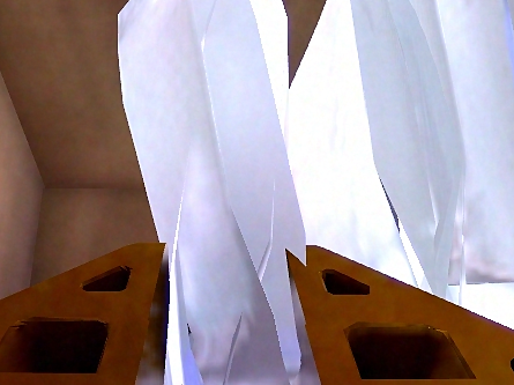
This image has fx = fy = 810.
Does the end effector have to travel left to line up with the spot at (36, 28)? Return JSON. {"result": true}
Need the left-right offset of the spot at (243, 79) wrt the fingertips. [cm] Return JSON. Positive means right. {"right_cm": 0.3}
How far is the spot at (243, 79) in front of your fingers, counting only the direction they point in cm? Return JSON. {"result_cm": 2.4}
